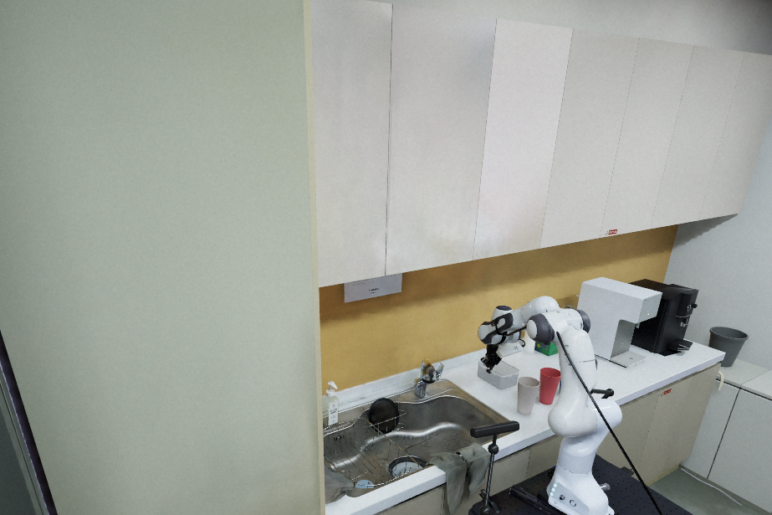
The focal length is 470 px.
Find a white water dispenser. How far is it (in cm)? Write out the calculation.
Position in the image: (609, 332)
Opposite edges: (602, 358), (622, 282)
Apparent size = √((622 - 602)² + (358 - 282)²) = 79 px
Actual size ≈ 42.0 cm
Distance from the camera = focal length · actual size / apparent size = 470 · 42.0 / 79 = 249.9 cm
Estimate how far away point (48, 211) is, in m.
0.875
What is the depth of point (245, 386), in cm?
120.7
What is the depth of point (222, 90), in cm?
95.3
